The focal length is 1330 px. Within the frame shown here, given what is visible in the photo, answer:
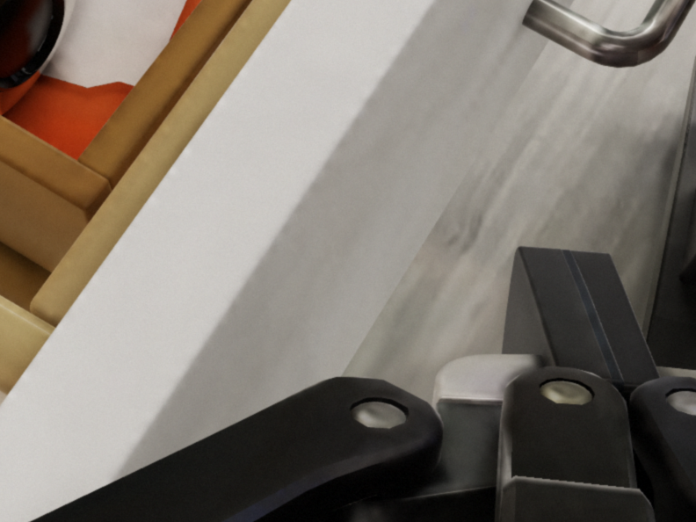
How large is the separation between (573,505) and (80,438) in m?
0.10

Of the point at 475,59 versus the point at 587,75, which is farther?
the point at 587,75

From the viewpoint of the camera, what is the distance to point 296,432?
0.12 metres

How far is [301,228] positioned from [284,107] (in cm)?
1.9

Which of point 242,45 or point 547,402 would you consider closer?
point 547,402

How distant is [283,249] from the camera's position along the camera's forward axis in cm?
20.2

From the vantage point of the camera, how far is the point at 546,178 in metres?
1.10

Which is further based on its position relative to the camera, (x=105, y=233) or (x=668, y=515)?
(x=105, y=233)

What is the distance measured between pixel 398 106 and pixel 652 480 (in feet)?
0.38

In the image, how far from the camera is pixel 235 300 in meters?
0.19

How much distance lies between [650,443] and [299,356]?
0.494 ft

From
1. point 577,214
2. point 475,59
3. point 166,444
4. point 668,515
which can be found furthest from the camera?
point 577,214

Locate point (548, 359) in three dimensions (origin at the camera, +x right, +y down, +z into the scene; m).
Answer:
(0.021, 0.011, 0.141)

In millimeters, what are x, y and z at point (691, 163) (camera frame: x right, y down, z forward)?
(257, -73, 991)

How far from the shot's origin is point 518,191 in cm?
109.1

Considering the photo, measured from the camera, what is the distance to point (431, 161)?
295mm

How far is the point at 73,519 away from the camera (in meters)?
0.10

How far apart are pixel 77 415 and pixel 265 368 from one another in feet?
0.20

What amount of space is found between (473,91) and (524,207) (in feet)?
2.61

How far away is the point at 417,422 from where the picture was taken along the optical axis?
0.12 metres

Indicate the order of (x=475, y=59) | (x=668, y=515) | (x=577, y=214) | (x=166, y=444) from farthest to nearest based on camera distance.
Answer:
1. (x=577, y=214)
2. (x=475, y=59)
3. (x=166, y=444)
4. (x=668, y=515)

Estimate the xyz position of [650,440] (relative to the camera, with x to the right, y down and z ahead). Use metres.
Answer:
(0.028, 0.017, 0.122)

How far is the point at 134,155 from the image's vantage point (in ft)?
0.80
